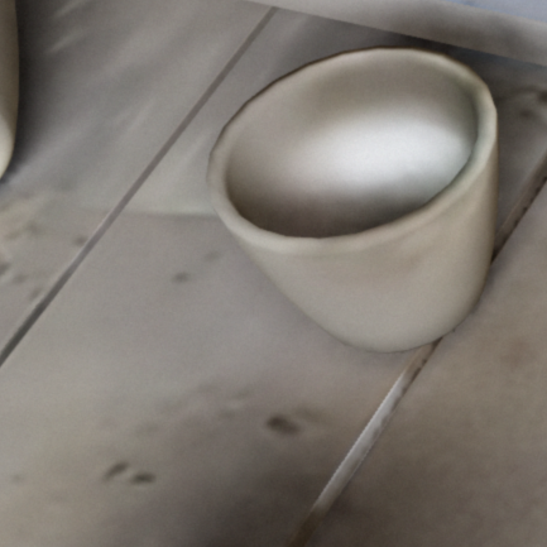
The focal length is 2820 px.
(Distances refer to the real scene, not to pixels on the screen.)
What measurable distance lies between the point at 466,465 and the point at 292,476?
0.108 feet

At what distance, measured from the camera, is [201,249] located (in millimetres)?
565

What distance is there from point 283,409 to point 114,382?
38 millimetres

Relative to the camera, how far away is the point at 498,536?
0.488 meters

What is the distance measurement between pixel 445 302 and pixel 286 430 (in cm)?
3.8

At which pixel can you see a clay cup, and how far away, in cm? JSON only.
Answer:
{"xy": [355, 191], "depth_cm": 54.2}

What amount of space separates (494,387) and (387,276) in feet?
0.104

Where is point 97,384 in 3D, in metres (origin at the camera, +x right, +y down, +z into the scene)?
(-0.034, 0.021, 0.545)

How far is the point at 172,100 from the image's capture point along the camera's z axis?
1.978 ft

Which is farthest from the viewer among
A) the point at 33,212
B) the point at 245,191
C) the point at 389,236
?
the point at 33,212

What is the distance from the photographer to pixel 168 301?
0.557 metres

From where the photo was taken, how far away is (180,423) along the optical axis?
531 millimetres

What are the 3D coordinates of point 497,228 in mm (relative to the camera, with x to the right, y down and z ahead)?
(43, -9, 544)

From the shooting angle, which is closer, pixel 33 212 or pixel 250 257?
pixel 250 257

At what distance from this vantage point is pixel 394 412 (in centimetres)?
51.7

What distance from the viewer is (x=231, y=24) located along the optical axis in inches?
24.26

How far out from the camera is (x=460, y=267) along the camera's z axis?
509mm

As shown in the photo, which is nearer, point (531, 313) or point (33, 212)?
point (531, 313)
